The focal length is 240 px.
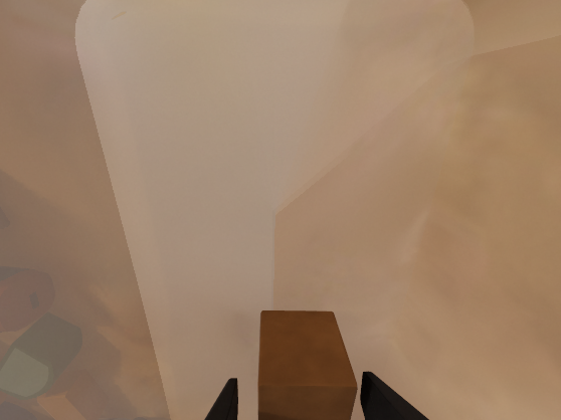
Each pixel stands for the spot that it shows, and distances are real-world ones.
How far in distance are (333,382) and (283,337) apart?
21 mm

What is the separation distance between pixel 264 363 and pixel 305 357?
13mm

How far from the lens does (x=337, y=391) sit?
7.0 cm

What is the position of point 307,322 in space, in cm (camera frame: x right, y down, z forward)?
(1.0, 4.6, 9.1)

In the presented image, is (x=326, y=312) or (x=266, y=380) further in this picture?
(x=326, y=312)

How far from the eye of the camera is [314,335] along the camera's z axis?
0.281 ft

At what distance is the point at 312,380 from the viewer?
71 millimetres

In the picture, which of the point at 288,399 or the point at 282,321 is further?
the point at 282,321

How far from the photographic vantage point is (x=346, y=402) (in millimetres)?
72

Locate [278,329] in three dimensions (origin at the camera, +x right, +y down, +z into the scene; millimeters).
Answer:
(-1, 47, 87)

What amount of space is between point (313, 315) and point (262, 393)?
0.110ft

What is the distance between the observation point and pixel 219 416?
0.065 meters

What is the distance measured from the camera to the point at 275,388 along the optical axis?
6.9 centimetres

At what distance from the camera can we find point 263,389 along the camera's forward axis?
69mm

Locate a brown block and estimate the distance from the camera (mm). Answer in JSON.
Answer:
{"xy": [321, 409], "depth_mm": 73}

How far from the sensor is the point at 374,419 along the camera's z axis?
3.13 inches
